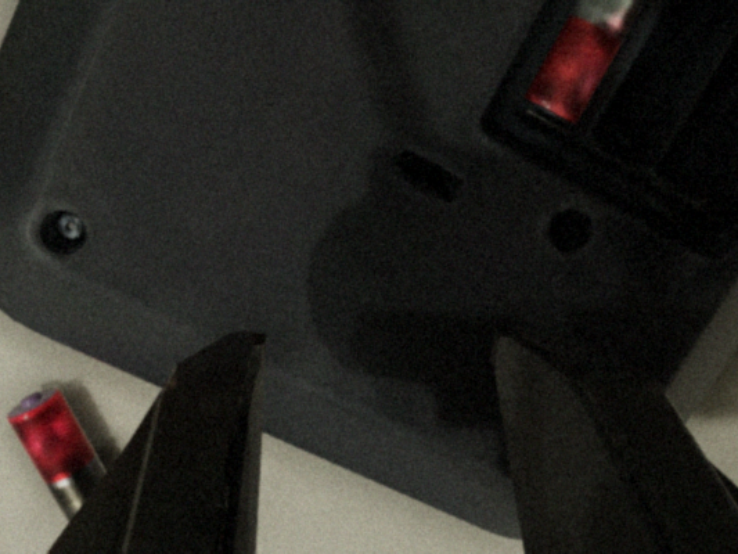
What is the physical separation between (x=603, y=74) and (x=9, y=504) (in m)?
0.13

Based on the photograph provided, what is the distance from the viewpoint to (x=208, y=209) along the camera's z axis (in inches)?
4.82

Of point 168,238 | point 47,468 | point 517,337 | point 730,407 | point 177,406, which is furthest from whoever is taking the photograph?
point 730,407

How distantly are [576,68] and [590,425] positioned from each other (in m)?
0.07

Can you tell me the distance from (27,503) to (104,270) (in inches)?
2.43

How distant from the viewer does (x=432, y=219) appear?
0.13 metres

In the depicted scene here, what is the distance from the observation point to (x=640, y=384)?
0.08m

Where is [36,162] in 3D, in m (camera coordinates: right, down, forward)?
(-0.050, -0.017, 0.119)

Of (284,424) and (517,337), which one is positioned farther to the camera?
(284,424)

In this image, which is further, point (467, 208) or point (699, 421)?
point (699, 421)

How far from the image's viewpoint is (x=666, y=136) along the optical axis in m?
0.13

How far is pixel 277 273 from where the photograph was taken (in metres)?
0.13

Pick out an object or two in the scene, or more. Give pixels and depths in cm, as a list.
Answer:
- battery (47, 413): 14.2 cm

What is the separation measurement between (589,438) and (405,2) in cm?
7.1

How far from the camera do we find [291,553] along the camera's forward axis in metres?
0.16

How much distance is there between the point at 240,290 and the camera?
126 mm

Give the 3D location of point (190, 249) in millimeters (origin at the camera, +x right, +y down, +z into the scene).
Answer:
(-28, -4, 124)

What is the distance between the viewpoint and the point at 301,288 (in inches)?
5.00
